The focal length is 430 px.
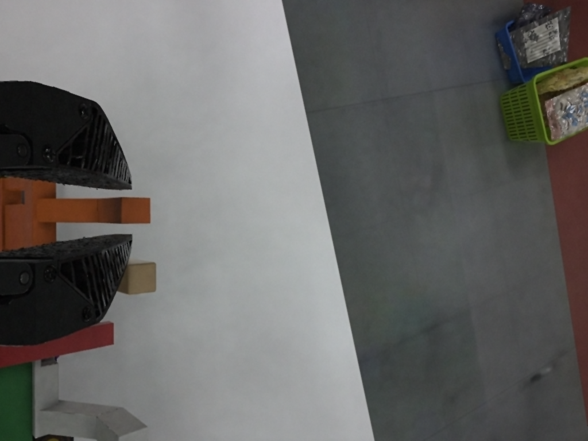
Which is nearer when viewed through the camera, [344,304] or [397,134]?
[344,304]

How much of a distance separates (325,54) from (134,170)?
1.10 meters

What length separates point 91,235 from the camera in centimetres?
35.9

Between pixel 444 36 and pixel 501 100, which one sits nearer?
pixel 444 36

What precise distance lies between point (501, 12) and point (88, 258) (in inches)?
76.48

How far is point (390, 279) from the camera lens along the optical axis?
1466 millimetres

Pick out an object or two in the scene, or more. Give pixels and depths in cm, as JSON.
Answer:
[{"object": "light grey bent bar", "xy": [104, 426], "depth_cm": 20.6}, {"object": "blue tray", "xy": [527, 38], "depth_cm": 160.1}, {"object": "green basket", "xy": [545, 108], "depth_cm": 162.8}]

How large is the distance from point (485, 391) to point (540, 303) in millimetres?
447

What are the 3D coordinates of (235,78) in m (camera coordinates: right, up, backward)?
(-0.056, 0.134, -0.411)

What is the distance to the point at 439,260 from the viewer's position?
61.43 inches

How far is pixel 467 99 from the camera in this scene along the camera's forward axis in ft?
5.28

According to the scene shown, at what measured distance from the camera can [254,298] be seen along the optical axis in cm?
42.3

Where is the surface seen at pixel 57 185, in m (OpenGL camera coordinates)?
(-0.190, 0.028, -0.348)

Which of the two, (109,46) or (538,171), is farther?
(538,171)

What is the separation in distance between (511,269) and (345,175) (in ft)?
2.79

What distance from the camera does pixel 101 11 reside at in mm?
360

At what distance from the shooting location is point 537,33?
1.58m

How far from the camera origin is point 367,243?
1.42 metres
